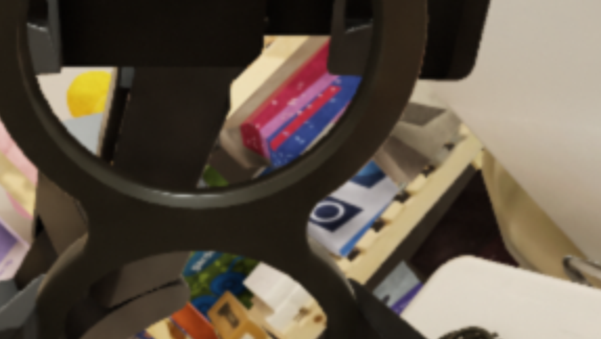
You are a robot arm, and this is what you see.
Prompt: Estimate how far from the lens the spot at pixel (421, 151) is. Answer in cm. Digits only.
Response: 131

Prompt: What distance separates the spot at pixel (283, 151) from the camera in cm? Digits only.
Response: 121

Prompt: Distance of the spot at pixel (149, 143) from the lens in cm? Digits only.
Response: 28

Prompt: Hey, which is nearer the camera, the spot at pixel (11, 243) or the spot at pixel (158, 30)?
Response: spot at pixel (158, 30)

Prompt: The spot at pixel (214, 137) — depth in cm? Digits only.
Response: 29

